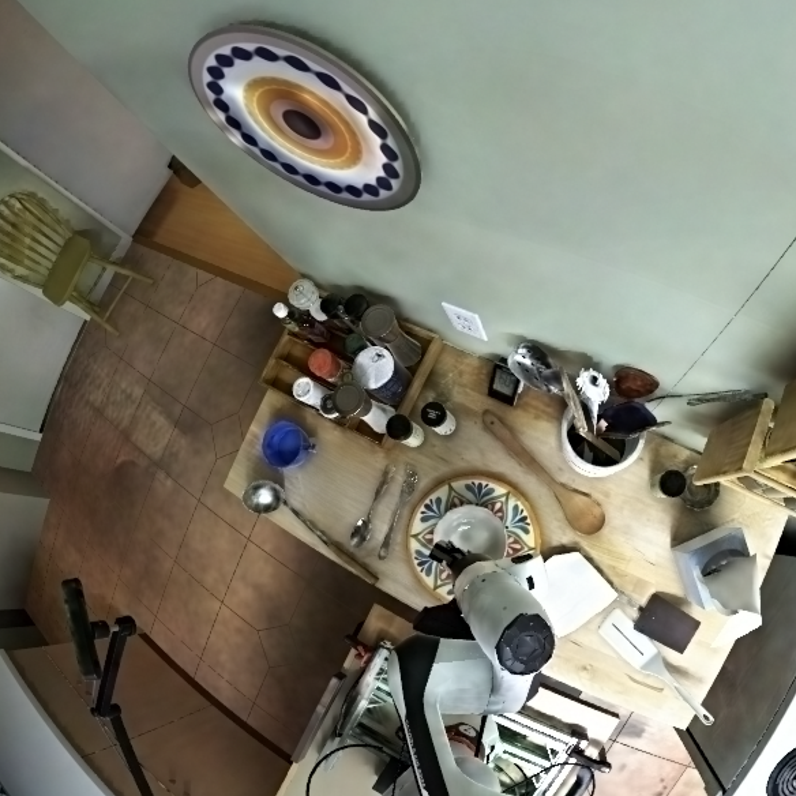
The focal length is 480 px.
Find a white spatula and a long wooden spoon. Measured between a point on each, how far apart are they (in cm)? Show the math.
White spatula: pixel (649, 661), depth ~ 81.4 cm
Long wooden spoon: pixel (584, 511), depth ~ 91.0 cm
Offset across the image ~ 32.6 cm
Depth offset = 91.0 - 81.4 = 9.6 cm
Total distance = sqrt(offset across the image**2 + depth offset**2) = sqrt(32.6**2 + 9.6**2) = 34.0 cm
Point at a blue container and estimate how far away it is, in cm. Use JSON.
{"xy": [280, 450], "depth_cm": 105.9}
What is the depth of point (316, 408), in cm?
105.8
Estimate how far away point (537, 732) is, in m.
0.85
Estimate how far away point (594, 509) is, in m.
0.91
